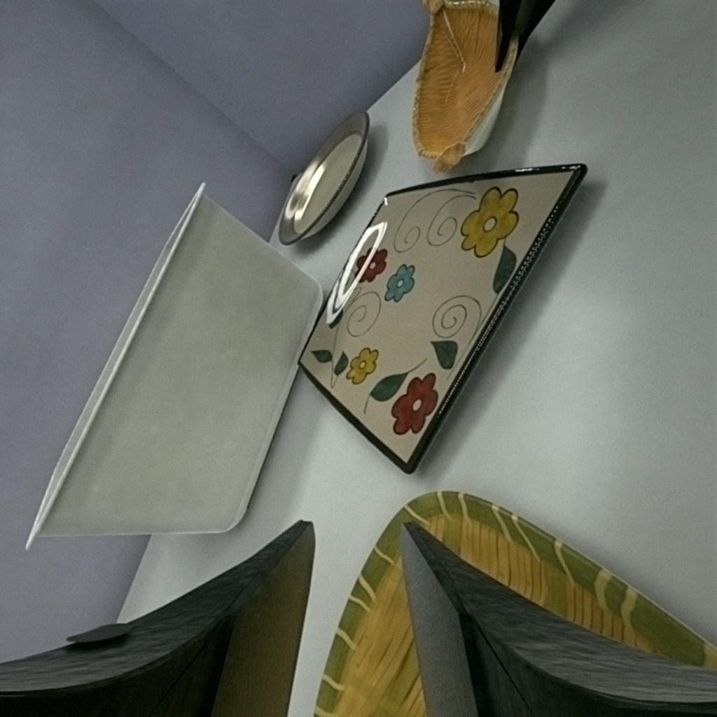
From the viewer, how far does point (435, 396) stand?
0.217 metres

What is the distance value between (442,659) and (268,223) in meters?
0.799

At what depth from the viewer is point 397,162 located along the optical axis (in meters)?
0.422

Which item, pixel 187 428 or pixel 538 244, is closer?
pixel 538 244

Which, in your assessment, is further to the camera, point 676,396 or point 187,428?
point 187,428

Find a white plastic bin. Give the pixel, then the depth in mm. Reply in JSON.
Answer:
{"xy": [176, 377], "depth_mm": 311}

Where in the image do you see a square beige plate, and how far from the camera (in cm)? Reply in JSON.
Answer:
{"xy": [422, 321], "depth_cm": 26.6}

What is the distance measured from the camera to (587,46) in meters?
0.256

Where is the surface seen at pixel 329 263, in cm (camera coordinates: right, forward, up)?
(-3.9, 46.1, 12.7)

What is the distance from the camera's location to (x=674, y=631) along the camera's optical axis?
9.7 cm

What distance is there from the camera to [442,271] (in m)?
0.271

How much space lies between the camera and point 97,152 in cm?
56.8

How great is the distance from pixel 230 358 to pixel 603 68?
0.372 m

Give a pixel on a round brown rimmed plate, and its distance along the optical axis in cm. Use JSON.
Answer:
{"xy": [344, 164], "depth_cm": 54.1}

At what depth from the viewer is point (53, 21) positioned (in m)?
0.540

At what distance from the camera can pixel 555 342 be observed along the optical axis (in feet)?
0.621

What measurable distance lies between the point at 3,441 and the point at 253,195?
0.593 m

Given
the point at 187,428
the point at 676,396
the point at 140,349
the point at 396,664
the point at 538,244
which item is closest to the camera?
the point at 676,396

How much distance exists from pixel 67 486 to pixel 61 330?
38.3 centimetres

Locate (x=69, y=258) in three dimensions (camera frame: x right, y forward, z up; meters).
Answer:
(-0.453, 0.541, 0.157)
